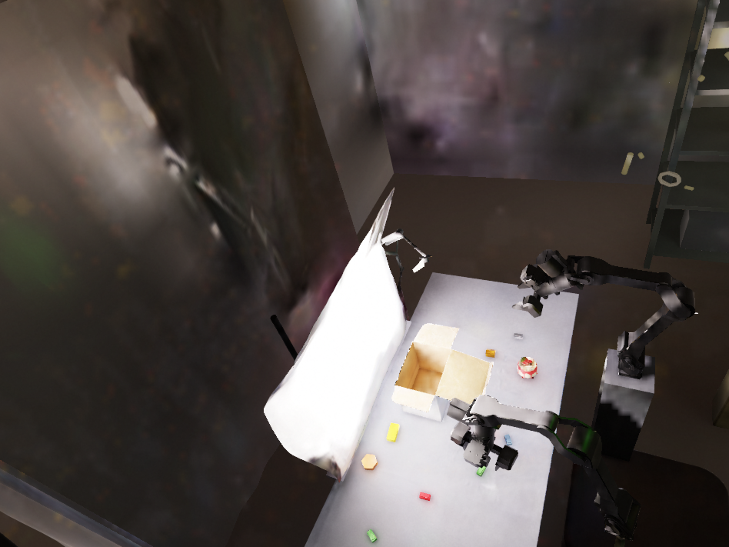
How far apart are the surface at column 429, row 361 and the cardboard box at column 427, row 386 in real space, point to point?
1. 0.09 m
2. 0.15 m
1
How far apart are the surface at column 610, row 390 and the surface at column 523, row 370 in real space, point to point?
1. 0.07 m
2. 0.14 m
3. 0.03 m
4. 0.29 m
4
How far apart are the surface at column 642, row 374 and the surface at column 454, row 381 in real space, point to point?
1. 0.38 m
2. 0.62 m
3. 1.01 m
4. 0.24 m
2
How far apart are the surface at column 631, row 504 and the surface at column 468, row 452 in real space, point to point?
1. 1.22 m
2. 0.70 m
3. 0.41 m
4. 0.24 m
3
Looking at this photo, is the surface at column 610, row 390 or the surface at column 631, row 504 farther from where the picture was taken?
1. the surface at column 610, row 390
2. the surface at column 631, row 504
1
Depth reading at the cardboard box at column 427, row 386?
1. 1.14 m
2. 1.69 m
2
